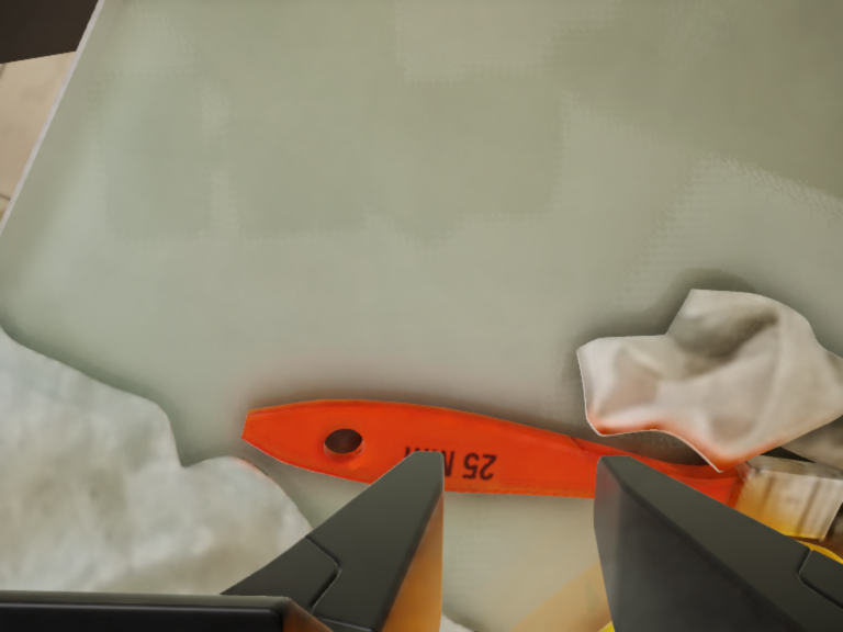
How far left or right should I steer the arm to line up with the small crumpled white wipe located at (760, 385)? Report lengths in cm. right: 5.9 cm
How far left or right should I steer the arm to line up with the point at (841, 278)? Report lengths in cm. right: 8.7 cm
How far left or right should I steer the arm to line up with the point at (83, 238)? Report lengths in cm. left: 8.6 cm
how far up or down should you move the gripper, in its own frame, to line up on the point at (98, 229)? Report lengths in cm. up: 2.4 cm
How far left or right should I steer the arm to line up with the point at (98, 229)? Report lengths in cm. left: 8.3 cm
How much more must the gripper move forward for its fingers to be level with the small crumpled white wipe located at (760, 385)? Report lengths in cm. 6.7 cm
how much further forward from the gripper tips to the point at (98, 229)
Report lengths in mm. 67 mm
